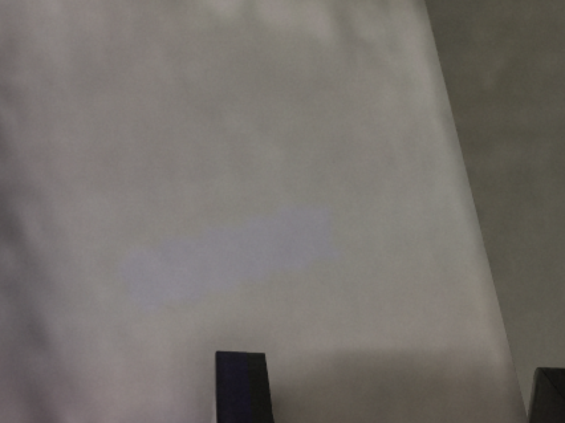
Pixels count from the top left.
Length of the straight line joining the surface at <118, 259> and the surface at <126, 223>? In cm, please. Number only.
0.6

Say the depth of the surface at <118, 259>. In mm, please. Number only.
168

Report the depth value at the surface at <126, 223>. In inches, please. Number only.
6.7

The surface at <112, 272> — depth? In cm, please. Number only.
16.7

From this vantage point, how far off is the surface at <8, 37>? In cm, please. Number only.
16.4

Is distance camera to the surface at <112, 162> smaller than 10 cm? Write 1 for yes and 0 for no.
0

